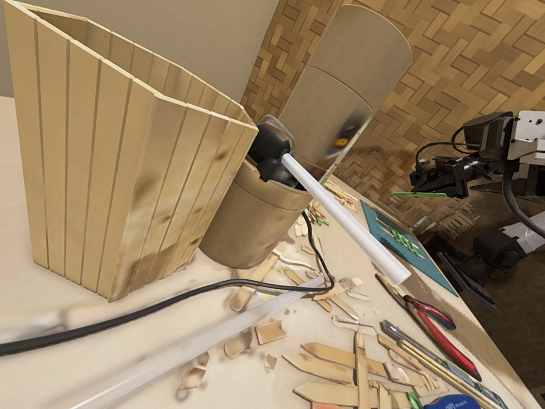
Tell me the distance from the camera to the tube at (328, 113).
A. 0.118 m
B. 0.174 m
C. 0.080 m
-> B.
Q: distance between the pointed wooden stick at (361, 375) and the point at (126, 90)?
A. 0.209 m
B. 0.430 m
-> A.
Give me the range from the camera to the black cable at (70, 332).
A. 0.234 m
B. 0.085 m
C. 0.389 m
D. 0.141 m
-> B.
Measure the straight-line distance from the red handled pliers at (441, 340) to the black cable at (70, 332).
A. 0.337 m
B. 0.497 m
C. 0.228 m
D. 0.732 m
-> A.
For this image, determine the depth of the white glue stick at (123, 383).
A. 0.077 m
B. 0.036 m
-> A.
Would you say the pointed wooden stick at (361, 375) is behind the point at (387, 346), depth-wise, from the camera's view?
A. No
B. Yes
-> A.
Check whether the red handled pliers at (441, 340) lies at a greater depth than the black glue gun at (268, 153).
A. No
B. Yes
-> B.
